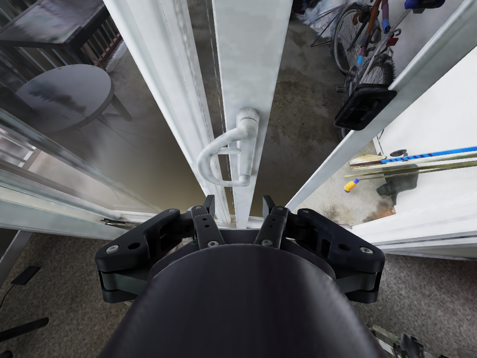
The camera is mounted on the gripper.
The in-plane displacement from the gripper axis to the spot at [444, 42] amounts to 0.249 m right and 0.182 m up.
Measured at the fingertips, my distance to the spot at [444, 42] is 0.314 m.
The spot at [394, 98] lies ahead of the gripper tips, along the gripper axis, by 0.123 m.
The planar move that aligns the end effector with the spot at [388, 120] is 0.279 m right and 0.103 m up.
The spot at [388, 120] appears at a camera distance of 0.313 m.
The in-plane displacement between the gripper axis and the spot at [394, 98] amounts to 0.254 m right and 0.134 m up.
